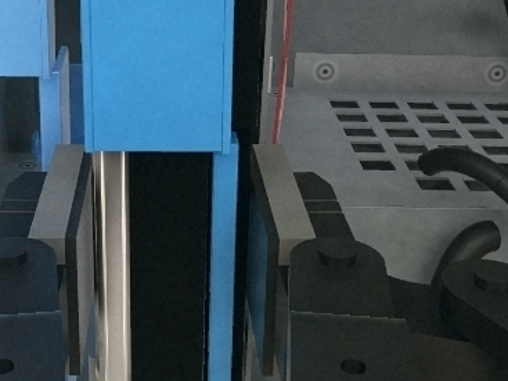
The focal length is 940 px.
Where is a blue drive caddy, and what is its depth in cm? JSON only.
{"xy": [188, 252], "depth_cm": 14.2}
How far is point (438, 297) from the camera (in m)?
0.12
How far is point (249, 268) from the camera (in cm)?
15.0
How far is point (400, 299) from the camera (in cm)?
12.0
